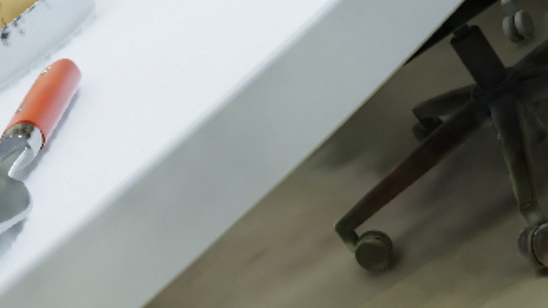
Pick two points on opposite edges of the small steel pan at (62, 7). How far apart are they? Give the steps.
Real span ≈ 2.5 cm
Edge pixels: (27, 10), (55, 48)
Span in pixels = √((55 − 27)² + (48 − 10)²) = 47 px
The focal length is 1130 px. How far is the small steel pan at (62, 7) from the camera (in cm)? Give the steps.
Depth = focal length × real span / span in pixels = 1130 × 2.5 / 47 = 60.1 cm
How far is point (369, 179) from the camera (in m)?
2.327
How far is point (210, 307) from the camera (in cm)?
228.9
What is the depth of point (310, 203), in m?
2.429
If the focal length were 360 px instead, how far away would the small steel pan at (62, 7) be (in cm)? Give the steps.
Depth = focal length × real span / span in pixels = 360 × 2.5 / 47 = 19.1 cm
